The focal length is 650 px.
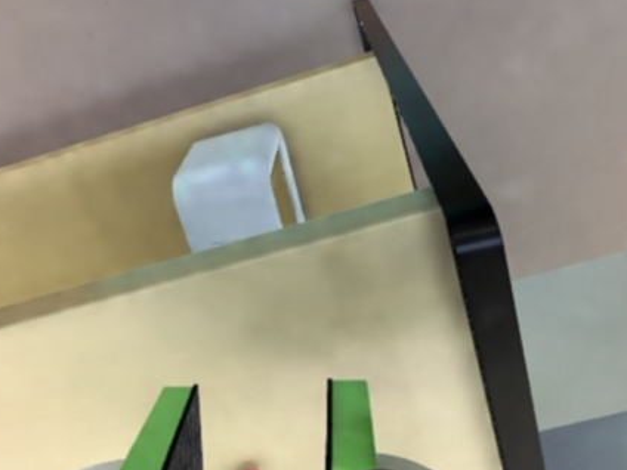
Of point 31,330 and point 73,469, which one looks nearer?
point 31,330

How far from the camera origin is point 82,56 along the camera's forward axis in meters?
0.48

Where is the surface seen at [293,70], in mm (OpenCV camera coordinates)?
(-15, -123, 490)

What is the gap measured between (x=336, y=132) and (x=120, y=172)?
0.389 feet

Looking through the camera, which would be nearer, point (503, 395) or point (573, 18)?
point (503, 395)

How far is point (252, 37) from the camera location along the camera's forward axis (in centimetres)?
47.9

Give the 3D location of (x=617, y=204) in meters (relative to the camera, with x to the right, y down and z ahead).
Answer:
(0.253, -0.025, 0.542)

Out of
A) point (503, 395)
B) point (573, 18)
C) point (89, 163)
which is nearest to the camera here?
point (503, 395)

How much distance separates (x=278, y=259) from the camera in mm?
171

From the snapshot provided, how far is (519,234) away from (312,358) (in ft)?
1.34

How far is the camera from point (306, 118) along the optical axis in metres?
0.34

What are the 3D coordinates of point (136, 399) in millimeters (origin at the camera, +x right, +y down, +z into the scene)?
(-53, 50, 193)

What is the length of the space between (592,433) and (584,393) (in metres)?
0.16

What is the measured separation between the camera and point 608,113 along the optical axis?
0.51 m

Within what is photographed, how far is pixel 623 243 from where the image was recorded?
1.835 feet

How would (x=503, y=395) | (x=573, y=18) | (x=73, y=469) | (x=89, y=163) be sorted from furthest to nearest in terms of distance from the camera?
(x=573, y=18)
(x=89, y=163)
(x=73, y=469)
(x=503, y=395)

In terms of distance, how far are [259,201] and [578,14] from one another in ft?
1.05

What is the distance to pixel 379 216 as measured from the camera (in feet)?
0.56

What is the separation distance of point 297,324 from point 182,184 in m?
0.13

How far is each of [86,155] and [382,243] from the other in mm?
231

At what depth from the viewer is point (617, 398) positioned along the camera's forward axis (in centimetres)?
175.9

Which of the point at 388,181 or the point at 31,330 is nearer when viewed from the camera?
the point at 31,330

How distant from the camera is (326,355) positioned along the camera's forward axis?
186mm
